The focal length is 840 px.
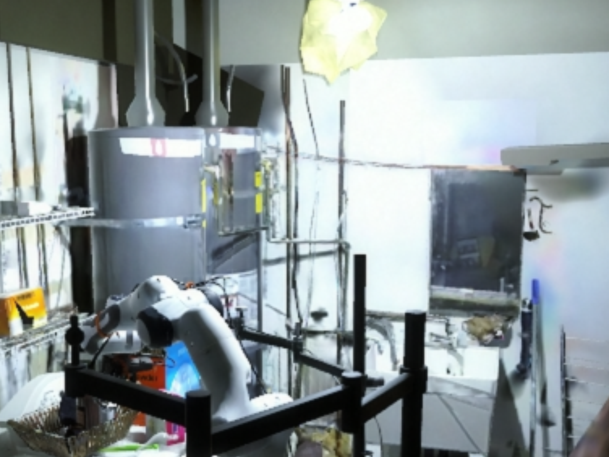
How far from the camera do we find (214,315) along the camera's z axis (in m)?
1.871

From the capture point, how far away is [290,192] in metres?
4.123

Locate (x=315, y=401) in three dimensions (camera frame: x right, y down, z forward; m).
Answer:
(0.014, 0.240, 1.156)

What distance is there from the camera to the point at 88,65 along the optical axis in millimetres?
3509

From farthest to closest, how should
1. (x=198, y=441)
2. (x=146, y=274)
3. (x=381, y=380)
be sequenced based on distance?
1. (x=146, y=274)
2. (x=381, y=380)
3. (x=198, y=441)

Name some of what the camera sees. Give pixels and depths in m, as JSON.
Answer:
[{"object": "orange box", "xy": [18, 302], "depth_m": 2.570}]

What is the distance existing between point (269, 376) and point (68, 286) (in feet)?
4.257

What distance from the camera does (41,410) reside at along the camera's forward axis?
257.0 cm

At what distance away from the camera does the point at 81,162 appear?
11.374 feet

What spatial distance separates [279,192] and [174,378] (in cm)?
164.9

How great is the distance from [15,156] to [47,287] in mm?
545

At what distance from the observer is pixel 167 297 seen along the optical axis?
6.532ft

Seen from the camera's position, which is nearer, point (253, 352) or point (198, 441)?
point (198, 441)

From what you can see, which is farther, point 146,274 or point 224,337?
point 146,274

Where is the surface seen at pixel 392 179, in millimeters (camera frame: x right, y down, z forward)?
(412, -230, 3990)

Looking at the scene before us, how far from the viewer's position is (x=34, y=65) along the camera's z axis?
10.267 ft

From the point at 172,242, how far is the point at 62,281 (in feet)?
1.654

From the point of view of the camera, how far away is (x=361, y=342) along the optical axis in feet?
6.918
